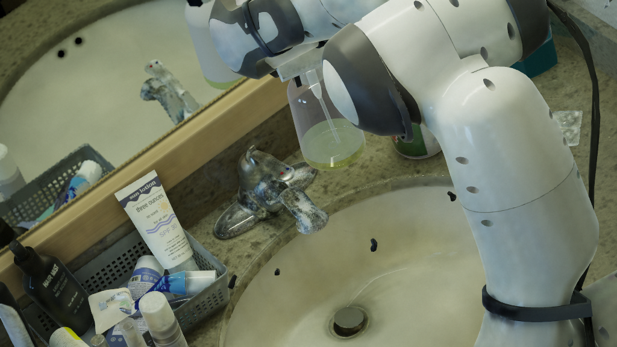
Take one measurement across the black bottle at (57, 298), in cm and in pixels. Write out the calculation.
Physical size ≈ 5.5 cm
Opposite edges: (45, 311), (76, 280)
Size in pixels = √((76 − 45)² + (311 − 280)²) = 44 px
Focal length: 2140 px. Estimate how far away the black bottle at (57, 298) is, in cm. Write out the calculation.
Depth = focal length × physical size / size in pixels = 2140 × 5.5 / 44 = 267.5 cm
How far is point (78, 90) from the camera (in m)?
2.570
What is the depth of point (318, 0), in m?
2.084
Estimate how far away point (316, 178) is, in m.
2.781
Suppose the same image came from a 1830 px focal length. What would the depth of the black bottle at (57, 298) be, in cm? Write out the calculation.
Depth = focal length × physical size / size in pixels = 1830 × 5.5 / 44 = 228.8 cm
